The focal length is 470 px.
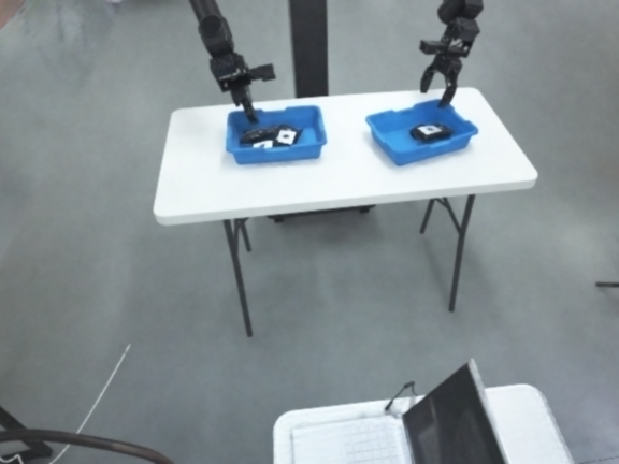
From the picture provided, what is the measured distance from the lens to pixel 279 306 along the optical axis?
2058 mm

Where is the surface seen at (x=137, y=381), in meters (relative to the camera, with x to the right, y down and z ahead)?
(-0.658, 0.576, 1.843)

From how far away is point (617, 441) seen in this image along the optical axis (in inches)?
61.99

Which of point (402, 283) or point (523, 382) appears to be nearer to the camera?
point (523, 382)

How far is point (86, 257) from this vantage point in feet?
7.599

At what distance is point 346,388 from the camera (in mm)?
1775

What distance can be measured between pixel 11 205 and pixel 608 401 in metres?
2.967

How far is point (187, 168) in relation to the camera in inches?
60.26

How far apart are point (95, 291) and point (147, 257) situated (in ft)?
0.889

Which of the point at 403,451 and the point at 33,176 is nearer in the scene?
the point at 403,451

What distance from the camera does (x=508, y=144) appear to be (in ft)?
5.105

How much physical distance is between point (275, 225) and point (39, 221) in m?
1.216

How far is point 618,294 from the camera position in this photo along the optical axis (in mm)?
2012

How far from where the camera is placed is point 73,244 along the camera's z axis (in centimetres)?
238.1

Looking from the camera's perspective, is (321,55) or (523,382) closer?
(523,382)

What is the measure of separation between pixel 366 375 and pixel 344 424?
87.3 cm

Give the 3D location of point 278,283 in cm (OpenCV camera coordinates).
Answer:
(-13.7, 23.4, 215.1)
